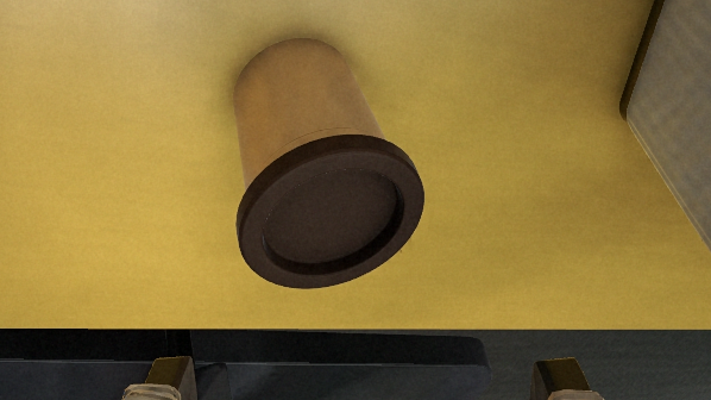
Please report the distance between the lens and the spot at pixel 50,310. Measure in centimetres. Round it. About 27 centimetres.
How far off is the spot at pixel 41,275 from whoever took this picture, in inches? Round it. About 10 inches.
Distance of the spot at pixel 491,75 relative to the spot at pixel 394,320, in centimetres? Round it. About 12 centimetres.
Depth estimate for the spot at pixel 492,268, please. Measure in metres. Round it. About 0.33 metres.
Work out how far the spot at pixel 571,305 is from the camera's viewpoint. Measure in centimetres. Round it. About 36 centimetres.
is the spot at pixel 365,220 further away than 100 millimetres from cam Yes.
